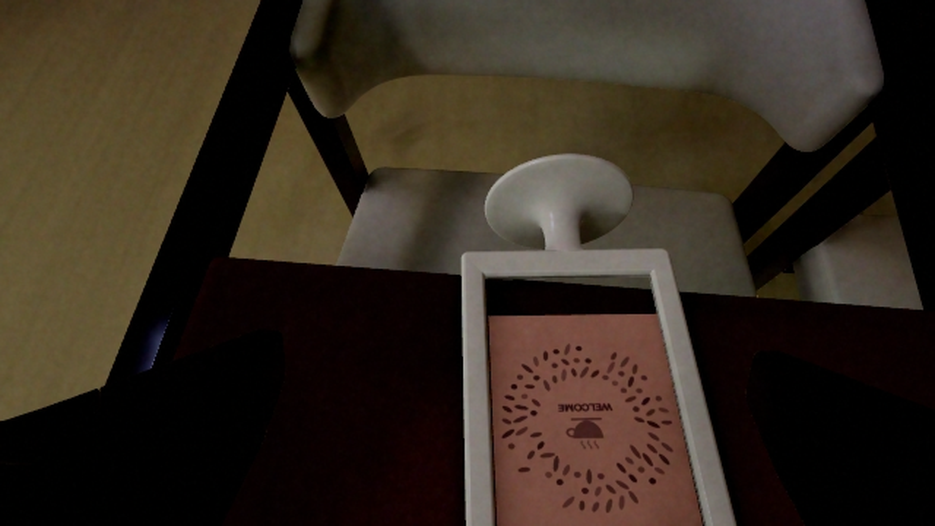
Query: Tell me how the hand must move, in its own frame, to be at point column 275, row 491.
[A] 10.0 centimetres right, 13.3 centimetres down, 12.3 centimetres forward
[B] 10.0 centimetres left, 13.3 centimetres down, 12.3 centimetres forward
[C] 10.0 centimetres left, 13.3 centimetres up, 12.3 centimetres forward
[D] 10.0 centimetres right, 13.3 centimetres up, 12.3 centimetres forward
Result: [B]
Query: In image space from the wrist cam, does the gripper go up or down toward point column 319, row 441?
[A] down
[B] up
Result: [A]
Query: Which way is the white sign holder seen at column 564, row 361 from the gripper, left or right?
[A] left
[B] right
Result: [B]
